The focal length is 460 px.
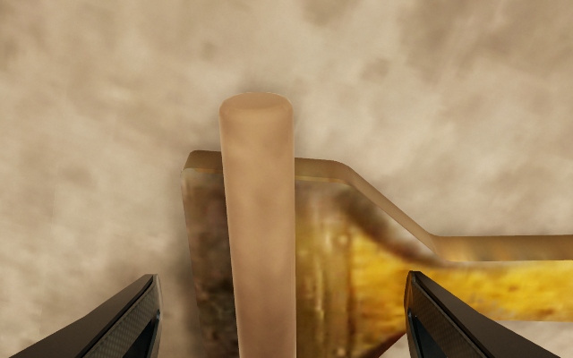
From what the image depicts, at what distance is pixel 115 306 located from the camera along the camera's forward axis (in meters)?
0.12

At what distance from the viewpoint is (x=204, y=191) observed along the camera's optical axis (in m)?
0.14

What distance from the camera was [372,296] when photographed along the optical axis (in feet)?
0.51

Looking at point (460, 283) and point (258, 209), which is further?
point (460, 283)

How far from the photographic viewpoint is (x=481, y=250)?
0.15 metres

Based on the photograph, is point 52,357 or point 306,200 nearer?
point 52,357

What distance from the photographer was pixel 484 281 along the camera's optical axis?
0.502ft

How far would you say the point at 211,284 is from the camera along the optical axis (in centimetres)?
15.3

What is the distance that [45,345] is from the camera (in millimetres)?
98

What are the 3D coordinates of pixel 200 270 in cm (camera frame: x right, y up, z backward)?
(-2.8, -3.0, -15.0)

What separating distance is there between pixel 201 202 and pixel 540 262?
0.361ft

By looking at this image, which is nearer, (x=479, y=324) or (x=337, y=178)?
(x=479, y=324)

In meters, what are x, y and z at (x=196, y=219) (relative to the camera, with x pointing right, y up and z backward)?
(-0.028, -0.012, -0.141)

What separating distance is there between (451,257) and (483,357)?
0.199ft

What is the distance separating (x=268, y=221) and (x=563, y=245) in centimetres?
10.5

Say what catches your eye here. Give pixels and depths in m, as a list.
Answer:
- brown screwdriver (271, 306): 0.132 m

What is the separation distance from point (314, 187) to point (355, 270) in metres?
0.03

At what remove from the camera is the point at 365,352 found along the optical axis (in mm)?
168
